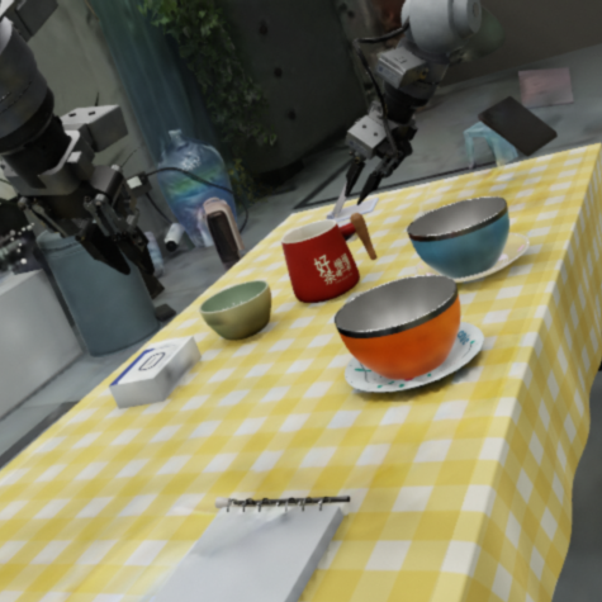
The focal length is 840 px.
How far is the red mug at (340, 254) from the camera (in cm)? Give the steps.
Real size ≈ 11.6 cm
Edges: (287, 270), (372, 246)
Size in pixels = sqrt((372 - 287)^2 + (270 - 246)^2) = 88 px
Depth = focal length * real size / size in pixels = 840 * 11.6 / 88 = 110.7 cm
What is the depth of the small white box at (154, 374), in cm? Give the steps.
Real size ≈ 12.6 cm
Edges: (121, 409), (193, 336)
Size in pixels = sqrt((193 - 121)^2 + (409 - 336)^2) = 103 px
Depth = focal length * real size / size in pixels = 840 * 12.6 / 103 = 102.8 cm
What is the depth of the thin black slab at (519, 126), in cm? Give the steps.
Real size ≈ 10.4 cm
Edges: (492, 106), (544, 145)
Size in pixels = sqrt((544 - 492)^2 + (145 - 106)^2) = 65 px
Depth = focal length * real size / size in pixels = 840 * 10.4 / 65 = 134.4 cm
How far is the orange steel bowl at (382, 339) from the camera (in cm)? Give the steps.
Real size ≈ 11.1 cm
Edges: (347, 347), (459, 310)
Size in pixels = sqrt((459 - 347)^2 + (347 - 310)^2) = 118 px
Depth = focal length * real size / size in pixels = 840 * 11.1 / 118 = 79.0 cm
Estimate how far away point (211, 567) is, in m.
0.601
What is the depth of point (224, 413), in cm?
86.8
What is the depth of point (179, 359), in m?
1.000
